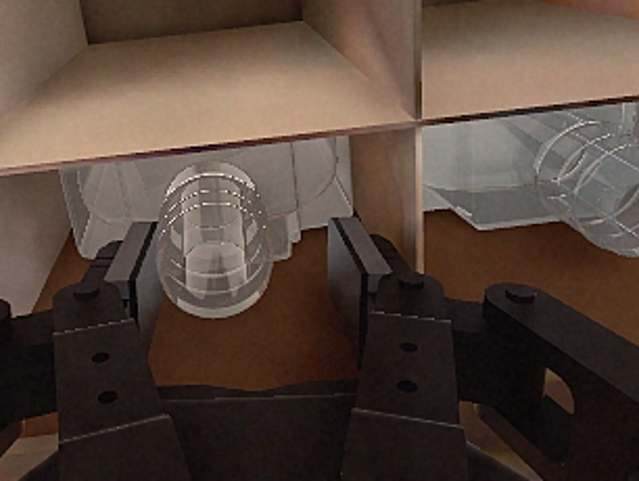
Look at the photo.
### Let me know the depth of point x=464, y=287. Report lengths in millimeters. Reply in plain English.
Looking through the camera, point x=464, y=287 is about 173 millimeters away.

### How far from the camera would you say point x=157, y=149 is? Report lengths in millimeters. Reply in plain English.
The distance from the camera to point x=157, y=149 is 126 millimeters.

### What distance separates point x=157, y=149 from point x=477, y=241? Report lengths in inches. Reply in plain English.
As the crow flies, point x=157, y=149 to point x=477, y=241 is 4.4 inches.

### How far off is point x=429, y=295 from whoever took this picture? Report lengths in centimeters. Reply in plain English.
The distance from the camera to point x=429, y=295 is 11.4 centimeters.

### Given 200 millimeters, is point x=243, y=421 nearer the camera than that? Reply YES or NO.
YES

